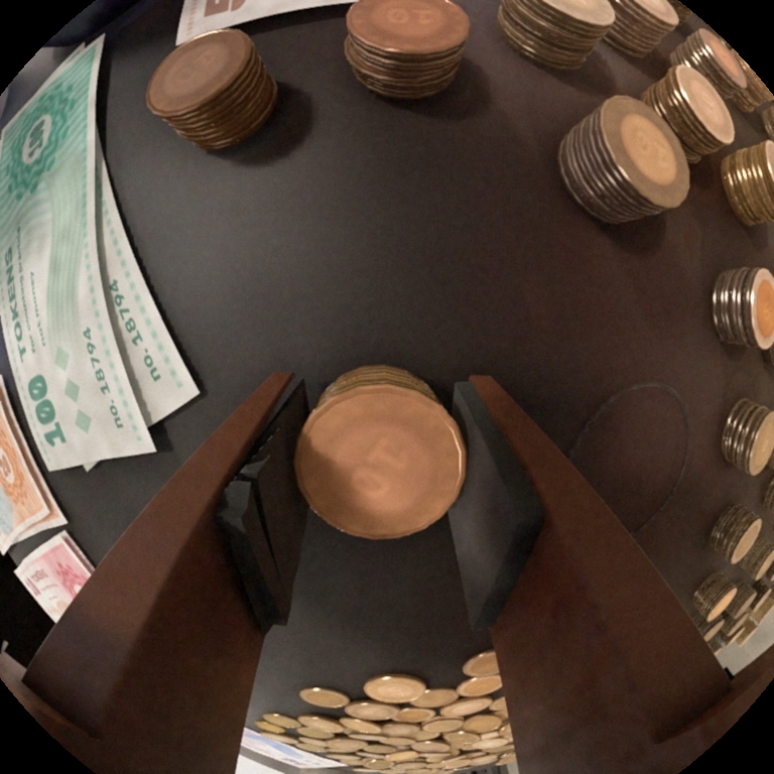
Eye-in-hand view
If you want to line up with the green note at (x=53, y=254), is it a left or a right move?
Left.
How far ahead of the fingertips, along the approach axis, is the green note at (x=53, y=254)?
0.7 in.
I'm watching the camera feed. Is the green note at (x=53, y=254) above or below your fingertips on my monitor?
Above.
